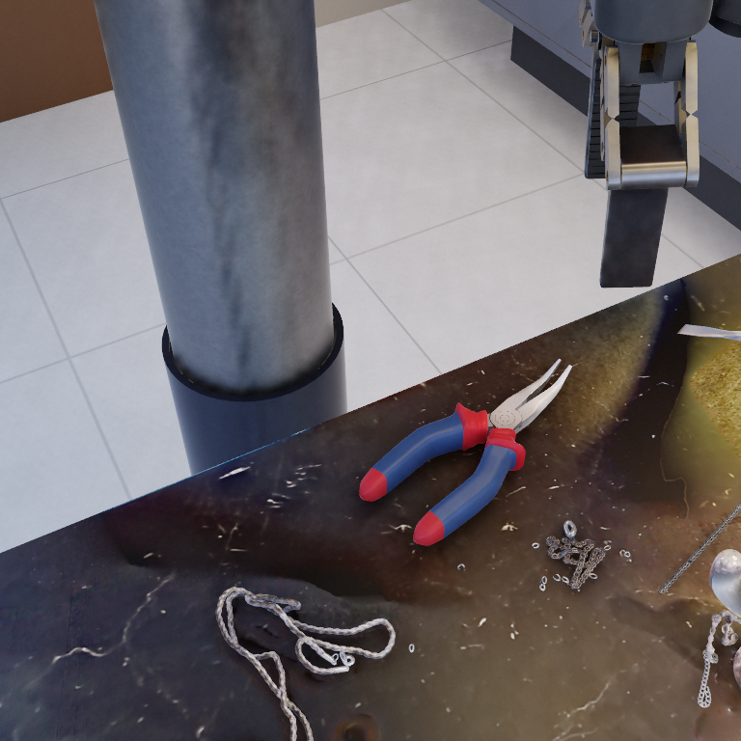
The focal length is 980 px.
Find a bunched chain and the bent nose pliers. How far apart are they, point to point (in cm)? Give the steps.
Bunched chain: at (556, 542), depth ≈ 54.5 cm
Bent nose pliers: at (450, 508), depth ≈ 53.9 cm
Offset across the image ≈ 6.3 cm
Depth offset = 54.5 - 53.9 = 0.6 cm
Straight-line distance = sqrt(offset across the image^2 + depth offset^2) = sqrt(6.3^2 + 0.6^2) = 6.3 cm
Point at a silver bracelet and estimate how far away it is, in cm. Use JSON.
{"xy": [734, 638], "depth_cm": 49.5}
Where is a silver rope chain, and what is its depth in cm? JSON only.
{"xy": [306, 663], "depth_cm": 49.3}
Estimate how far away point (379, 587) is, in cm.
53.6
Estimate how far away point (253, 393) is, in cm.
89.9
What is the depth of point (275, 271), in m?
0.81
